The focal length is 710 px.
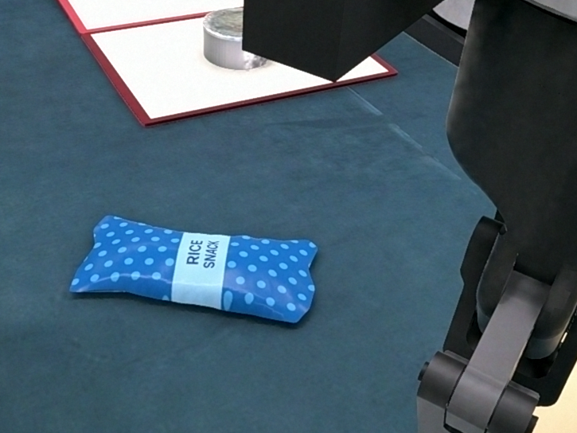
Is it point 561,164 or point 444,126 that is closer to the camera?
point 561,164

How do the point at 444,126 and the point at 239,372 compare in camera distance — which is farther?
the point at 444,126

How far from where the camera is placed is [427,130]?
52.9 cm

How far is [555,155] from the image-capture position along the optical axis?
0.478ft

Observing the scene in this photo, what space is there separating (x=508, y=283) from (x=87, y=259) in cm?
27.3

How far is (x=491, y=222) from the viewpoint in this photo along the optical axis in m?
0.19

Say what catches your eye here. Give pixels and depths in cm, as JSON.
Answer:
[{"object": "blue snack packet", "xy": [247, 261], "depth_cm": 37.8}]

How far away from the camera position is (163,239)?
0.39 m

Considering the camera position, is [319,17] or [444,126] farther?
[444,126]

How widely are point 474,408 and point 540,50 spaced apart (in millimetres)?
77

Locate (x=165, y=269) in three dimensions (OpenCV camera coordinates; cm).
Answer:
(-6.5, 2.8, 37.3)

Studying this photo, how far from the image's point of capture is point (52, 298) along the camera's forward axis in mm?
372

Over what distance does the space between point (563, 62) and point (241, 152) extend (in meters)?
0.36

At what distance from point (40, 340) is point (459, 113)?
0.847ft

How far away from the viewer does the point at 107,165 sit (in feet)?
1.53

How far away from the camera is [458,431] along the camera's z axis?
6.92 inches

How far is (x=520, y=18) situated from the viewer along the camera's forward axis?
141 mm

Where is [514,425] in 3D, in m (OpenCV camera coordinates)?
(0.049, 0.045, 0.152)
